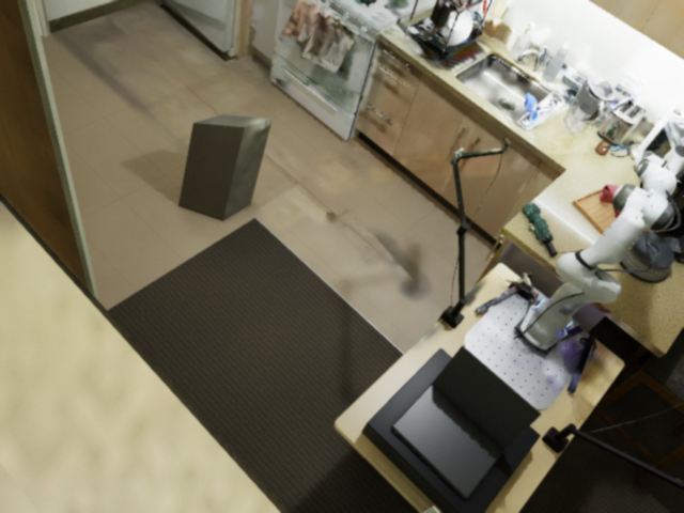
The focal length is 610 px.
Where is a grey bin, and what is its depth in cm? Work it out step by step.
Pixel: (243, 149)
Edges: (187, 155), (258, 172)
Apparent span = sqrt((258 - 187)^2 + (172 - 155)^2) = 73 px
True span: about 40.7 cm
Distance from the camera = focal length * true span / apparent span = 610 * 40.7 / 73 = 340.1 cm
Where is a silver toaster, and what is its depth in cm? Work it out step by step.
Pixel: (628, 119)
Edges: (610, 112), (633, 130)
Apparent span = sqrt((633 - 610)^2 + (130 - 112)^2) = 29 px
True span: about 15.9 cm
Distance from the camera = focal length * true span / apparent span = 610 * 15.9 / 29 = 334.4 cm
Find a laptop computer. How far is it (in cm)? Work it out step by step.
Pixel: (471, 397)
Edges: (427, 463), (502, 379)
Apparent span = sqrt((502 - 427)^2 + (463 - 379)^2) = 113 px
True span: about 38.2 cm
Distance from the camera = focal length * true span / apparent span = 610 * 38.2 / 113 = 206.2 cm
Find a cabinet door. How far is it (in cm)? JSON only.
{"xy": [436, 127], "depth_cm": 358.7}
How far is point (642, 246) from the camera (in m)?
2.76
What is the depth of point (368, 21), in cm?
349.0
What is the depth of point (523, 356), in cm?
253.3
